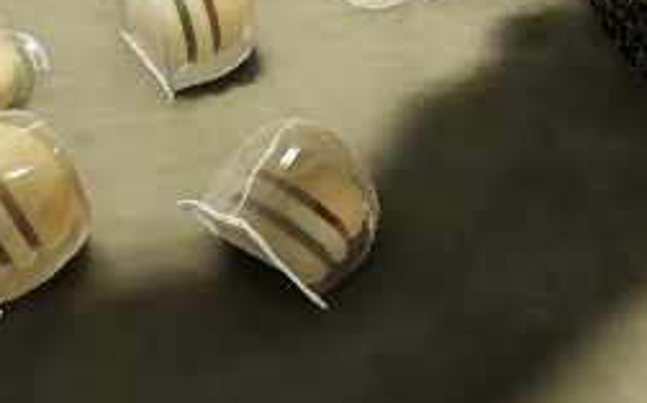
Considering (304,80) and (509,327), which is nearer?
(509,327)

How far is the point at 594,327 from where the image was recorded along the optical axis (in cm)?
27.1

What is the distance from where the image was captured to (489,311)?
0.899 ft

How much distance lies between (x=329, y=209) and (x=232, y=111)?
0.060 meters

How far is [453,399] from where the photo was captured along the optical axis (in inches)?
10.09

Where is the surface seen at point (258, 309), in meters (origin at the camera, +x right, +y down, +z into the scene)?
(-0.013, 0.022, 0.274)

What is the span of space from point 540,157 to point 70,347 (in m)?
0.118

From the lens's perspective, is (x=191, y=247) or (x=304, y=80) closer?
(x=191, y=247)

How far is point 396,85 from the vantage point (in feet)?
1.097

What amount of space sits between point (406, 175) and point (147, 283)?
0.218 feet

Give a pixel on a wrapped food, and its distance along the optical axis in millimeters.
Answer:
[288, 168], 273 millimeters

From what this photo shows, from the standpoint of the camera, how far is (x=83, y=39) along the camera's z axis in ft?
1.144

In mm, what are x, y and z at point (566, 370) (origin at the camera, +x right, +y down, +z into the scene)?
(48, 33, 262)

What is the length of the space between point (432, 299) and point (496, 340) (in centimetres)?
1.7

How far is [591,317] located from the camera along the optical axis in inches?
10.75

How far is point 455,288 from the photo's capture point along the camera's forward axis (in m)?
0.279

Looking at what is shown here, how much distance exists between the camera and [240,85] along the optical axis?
33.4 cm
